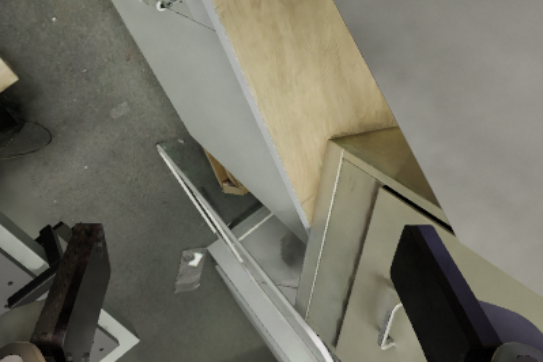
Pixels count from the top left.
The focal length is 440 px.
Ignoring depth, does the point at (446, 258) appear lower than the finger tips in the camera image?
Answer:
Yes.
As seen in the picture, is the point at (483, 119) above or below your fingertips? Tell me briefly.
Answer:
The point at (483, 119) appears above the fingertips in the picture.
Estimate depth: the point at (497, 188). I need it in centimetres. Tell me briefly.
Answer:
About 20.2 cm.
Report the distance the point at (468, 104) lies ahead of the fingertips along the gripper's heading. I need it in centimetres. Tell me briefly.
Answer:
4.0 cm forward.
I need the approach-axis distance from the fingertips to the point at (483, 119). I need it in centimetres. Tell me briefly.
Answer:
Around 3.7 cm forward.
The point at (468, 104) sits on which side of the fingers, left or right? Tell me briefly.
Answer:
Right, I think.
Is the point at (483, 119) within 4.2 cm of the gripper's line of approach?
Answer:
no
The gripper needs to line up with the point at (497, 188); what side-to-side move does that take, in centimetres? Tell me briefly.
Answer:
Roughly 11.8 cm to the right for the point at (497, 188).
